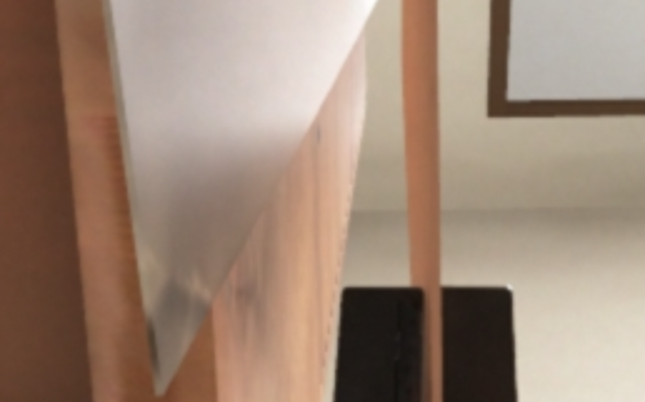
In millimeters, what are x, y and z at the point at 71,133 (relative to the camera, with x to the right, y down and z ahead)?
(-34, -9, 203)

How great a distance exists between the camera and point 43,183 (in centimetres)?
21.8

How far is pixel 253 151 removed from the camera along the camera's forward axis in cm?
24.5

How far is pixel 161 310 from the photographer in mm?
159

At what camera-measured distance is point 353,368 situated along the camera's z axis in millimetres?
117

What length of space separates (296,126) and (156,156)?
6.58 inches

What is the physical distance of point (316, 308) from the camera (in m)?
0.399

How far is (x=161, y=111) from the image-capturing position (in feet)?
0.531

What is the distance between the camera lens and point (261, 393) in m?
0.267

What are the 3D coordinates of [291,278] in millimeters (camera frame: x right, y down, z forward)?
(-7, 17, 327)

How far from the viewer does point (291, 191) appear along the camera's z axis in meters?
0.329

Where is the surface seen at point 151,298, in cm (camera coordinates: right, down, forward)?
(-1.8, 1.0, 15.4)

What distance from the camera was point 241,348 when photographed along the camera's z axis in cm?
24.1

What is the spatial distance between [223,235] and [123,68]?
6.8 cm
